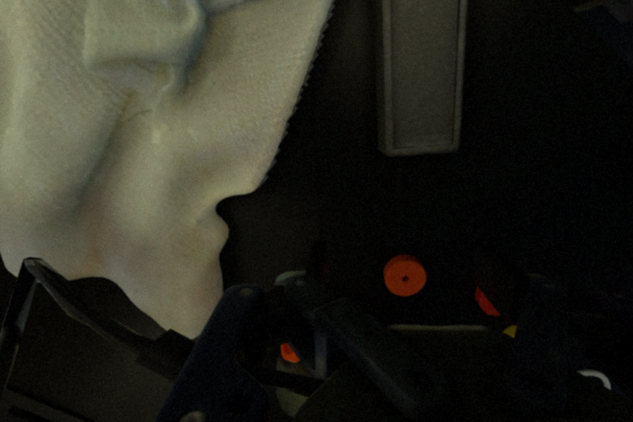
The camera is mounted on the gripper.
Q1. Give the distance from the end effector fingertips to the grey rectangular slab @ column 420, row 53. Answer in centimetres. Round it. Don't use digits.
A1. twelve centimetres

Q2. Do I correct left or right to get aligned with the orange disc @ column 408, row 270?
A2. right

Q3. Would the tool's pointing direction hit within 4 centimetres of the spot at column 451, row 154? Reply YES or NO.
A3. NO

